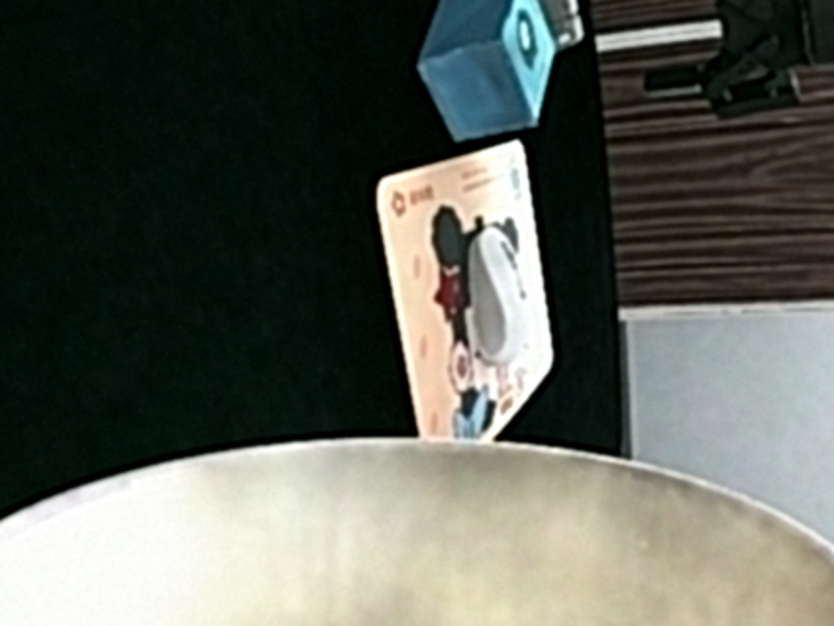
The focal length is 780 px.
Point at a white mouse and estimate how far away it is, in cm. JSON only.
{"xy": [497, 318], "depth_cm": 54.2}
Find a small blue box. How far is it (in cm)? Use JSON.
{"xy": [493, 67], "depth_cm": 47.5}
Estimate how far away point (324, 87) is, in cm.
39.6
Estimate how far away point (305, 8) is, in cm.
38.0
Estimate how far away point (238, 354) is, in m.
0.333
